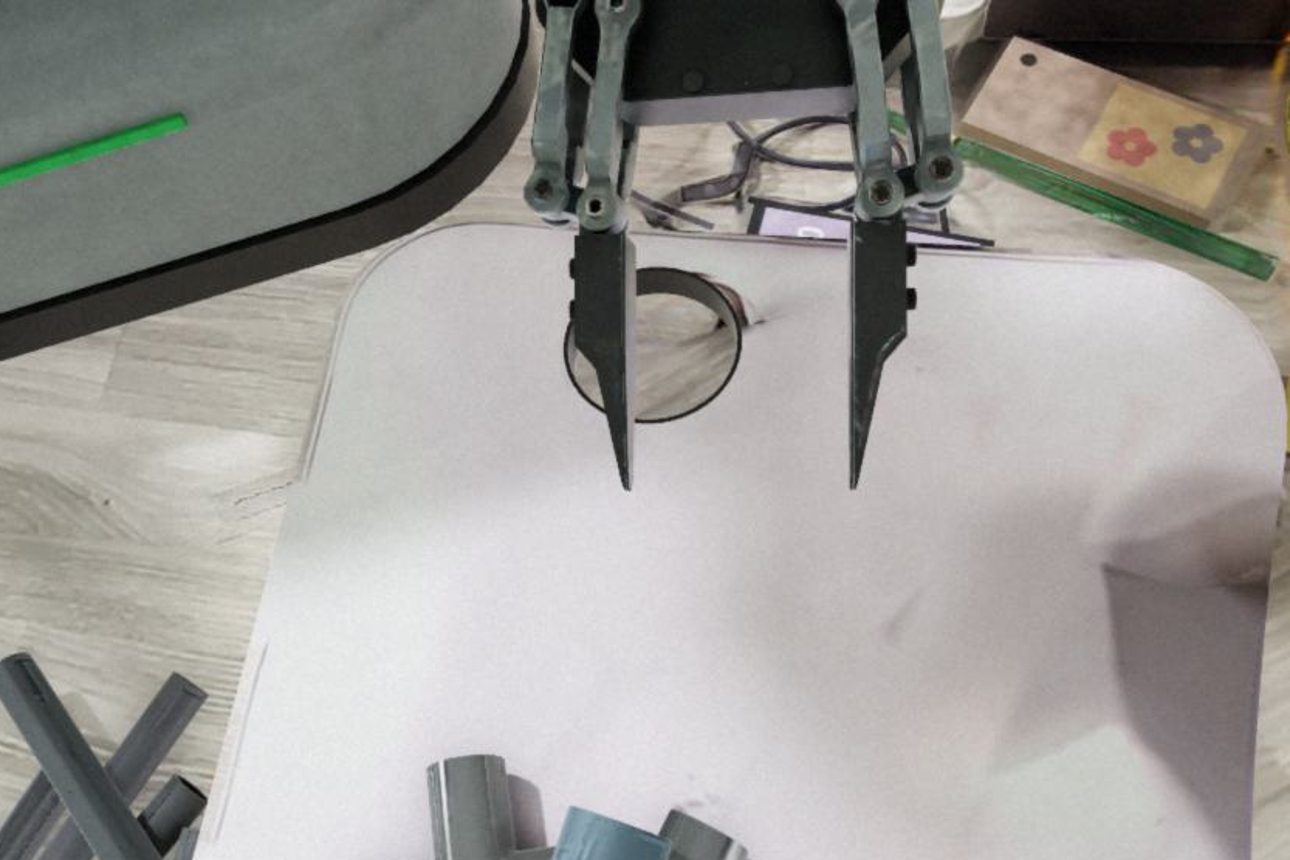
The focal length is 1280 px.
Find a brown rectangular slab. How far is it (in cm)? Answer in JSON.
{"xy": [1191, 140], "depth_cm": 82.9}
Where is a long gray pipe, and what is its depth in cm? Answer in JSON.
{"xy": [31, 701], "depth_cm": 78.0}
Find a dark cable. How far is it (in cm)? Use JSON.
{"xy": [744, 151], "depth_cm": 89.2}
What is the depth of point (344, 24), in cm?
71.6
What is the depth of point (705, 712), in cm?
49.6
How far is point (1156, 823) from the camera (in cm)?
45.0
